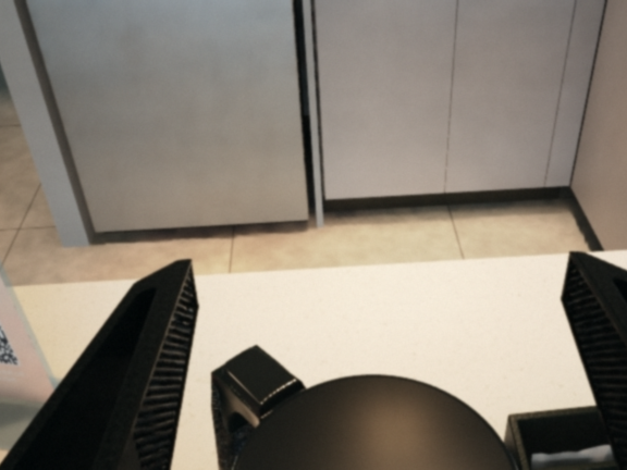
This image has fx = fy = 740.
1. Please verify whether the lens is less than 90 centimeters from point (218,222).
no
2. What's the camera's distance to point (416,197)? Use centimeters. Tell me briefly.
Measured from the camera, point (416,197) is 206.2 centimeters away.
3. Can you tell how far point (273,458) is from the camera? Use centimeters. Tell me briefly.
In camera coordinates, point (273,458) has a depth of 31.1 centimeters.
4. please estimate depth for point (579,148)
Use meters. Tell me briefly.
The camera sees point (579,148) at a depth of 1.885 meters.
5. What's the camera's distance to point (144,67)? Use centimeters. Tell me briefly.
The depth of point (144,67) is 171.0 centimeters.
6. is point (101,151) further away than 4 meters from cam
no
